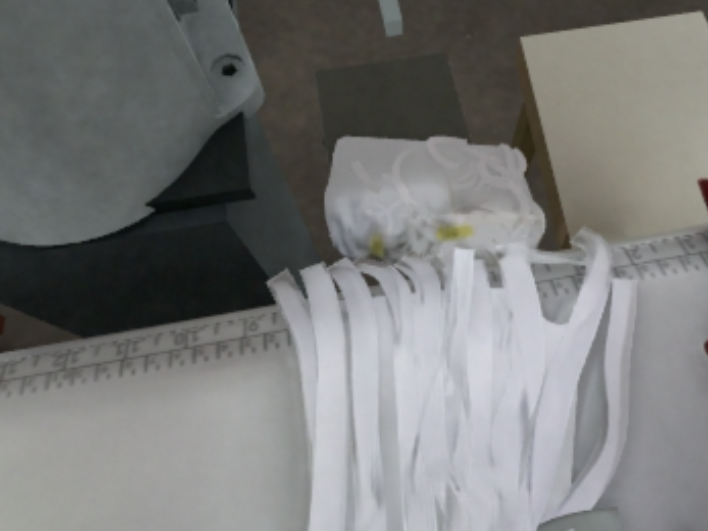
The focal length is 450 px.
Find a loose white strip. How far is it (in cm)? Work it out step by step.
Position in the image: (464, 276)
Endpoints: (458, 477), (460, 249)
Span in the image = sqrt((460 - 458)**2 + (477 - 249)**2) = 228 px
Real span ~ 9.3 cm
Distance = focal length * real span / span in the image = 450 * 9.3 / 228 = 18.4 cm
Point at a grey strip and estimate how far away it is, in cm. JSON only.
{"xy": [600, 521], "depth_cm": 17.0}
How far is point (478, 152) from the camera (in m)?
0.519
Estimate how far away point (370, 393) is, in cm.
17.5
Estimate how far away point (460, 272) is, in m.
0.191
